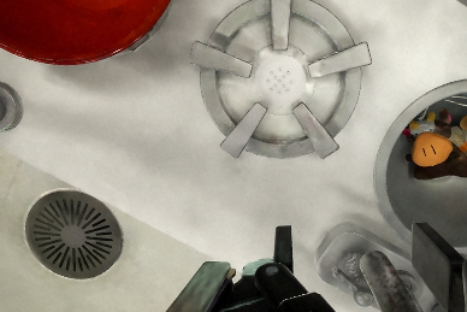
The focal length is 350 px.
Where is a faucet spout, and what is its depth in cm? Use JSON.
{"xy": [385, 294], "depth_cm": 19.1}
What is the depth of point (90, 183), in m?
0.314
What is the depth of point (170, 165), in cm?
30.9
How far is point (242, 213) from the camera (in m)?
0.319
